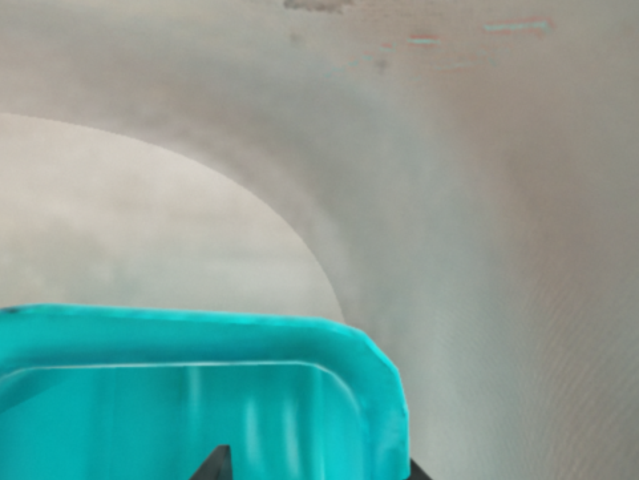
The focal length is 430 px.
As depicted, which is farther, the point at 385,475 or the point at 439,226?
the point at 439,226

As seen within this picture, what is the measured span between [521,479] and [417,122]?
3.84 inches

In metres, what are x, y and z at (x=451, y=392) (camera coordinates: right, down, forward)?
(0.039, 0.045, 0.130)

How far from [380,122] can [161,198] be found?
7.2cm

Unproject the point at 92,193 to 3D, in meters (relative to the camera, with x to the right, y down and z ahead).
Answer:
(-0.072, -0.015, 0.131)

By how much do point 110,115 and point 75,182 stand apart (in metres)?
0.024

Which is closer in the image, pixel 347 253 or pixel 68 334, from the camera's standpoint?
pixel 68 334

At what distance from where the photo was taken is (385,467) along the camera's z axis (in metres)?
0.081

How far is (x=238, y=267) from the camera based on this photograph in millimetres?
136

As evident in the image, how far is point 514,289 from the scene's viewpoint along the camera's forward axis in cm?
11.3

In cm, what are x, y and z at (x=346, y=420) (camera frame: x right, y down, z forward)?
(0.6, 3.9, 9.4)

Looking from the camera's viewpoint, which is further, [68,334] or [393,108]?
[393,108]

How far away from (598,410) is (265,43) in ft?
0.396

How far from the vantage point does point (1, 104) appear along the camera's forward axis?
12.7 cm

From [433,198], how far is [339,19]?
0.180 feet

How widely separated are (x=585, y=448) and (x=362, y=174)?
87 millimetres

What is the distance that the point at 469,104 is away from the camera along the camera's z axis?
0.336ft

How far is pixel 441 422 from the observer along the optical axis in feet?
0.433

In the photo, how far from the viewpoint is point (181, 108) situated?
0.132m

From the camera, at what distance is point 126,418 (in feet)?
0.414

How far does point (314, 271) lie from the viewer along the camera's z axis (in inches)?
5.43
